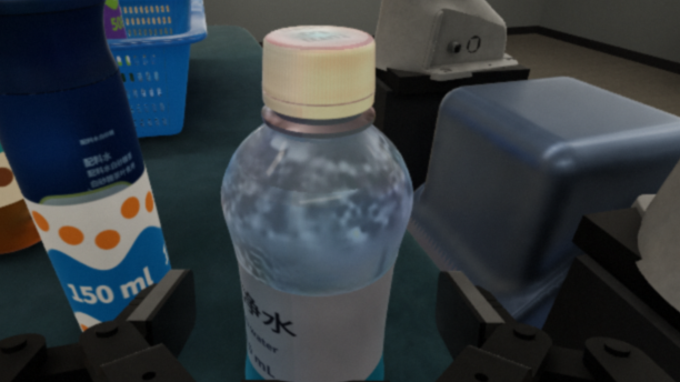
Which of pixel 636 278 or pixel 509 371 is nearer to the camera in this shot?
pixel 509 371

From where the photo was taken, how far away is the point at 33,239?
0.27m

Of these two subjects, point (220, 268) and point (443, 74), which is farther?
point (443, 74)

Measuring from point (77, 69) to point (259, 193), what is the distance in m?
0.08

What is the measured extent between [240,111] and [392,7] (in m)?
0.26

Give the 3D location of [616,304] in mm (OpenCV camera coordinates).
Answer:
(175, 73, 274)

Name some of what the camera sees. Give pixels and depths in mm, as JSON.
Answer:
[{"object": "blue basket", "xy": [177, 59], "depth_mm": 391}]

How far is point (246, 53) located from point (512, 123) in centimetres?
49.0

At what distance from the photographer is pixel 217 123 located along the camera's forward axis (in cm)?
47.2

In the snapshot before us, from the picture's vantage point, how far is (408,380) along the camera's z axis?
0.685 feet

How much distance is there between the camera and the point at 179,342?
0.13m

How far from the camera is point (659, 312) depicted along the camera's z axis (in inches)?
10.16

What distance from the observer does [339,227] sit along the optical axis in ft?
0.35

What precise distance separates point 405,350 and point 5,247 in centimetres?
26.3

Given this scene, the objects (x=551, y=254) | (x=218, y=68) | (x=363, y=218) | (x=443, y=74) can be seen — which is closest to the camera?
(x=363, y=218)

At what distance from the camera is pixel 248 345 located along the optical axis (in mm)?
157

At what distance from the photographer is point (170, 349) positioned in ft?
0.39

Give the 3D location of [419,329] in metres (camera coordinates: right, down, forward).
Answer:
(0.045, 0.078, 0.237)
